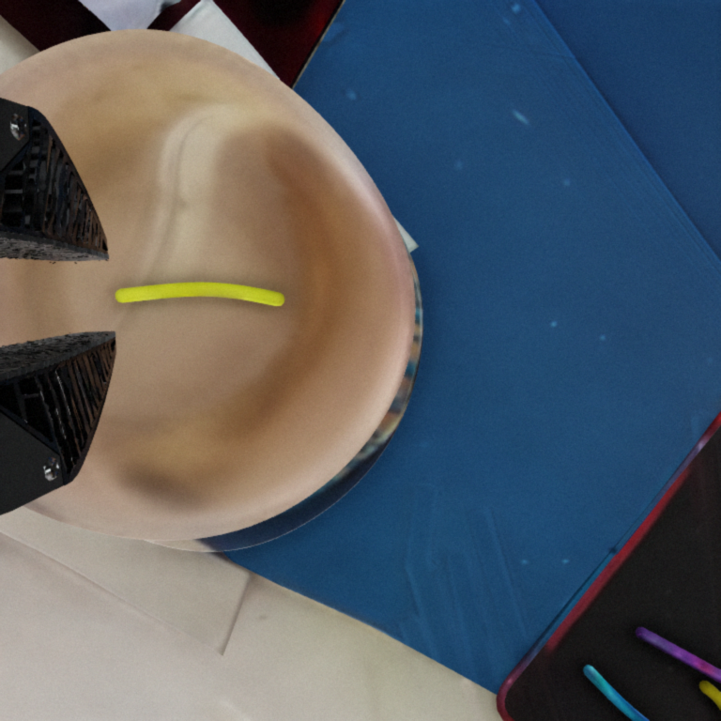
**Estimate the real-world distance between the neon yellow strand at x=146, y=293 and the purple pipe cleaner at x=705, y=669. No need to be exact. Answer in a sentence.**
The direct distance between the neon yellow strand at x=146, y=293 and the purple pipe cleaner at x=705, y=669 works out to 0.35 meters.

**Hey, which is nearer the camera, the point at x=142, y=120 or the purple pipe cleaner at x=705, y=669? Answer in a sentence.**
From the camera's viewpoint, the closer of the point at x=142, y=120 and the purple pipe cleaner at x=705, y=669 is the point at x=142, y=120.

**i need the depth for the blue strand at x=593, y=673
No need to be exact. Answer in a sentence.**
The blue strand at x=593, y=673 appears at a camera distance of 0.40 meters.

